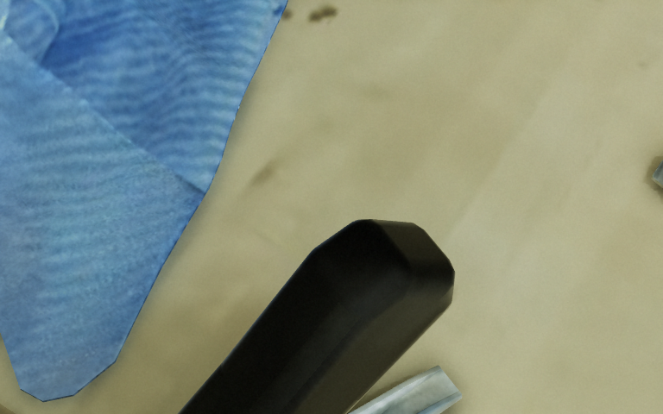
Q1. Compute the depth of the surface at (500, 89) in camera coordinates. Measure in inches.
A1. 17.6 inches

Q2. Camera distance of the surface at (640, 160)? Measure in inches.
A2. 16.8 inches

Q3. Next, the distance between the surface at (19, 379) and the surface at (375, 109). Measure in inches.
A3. 6.3 inches

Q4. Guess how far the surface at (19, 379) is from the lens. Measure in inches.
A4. 15.3 inches

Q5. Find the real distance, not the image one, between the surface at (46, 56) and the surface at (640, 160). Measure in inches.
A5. 8.5 inches

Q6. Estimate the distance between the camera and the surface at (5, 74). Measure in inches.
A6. 17.1 inches

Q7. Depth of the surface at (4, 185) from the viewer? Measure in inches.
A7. 17.0 inches

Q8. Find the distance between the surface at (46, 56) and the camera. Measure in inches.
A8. 17.1 inches

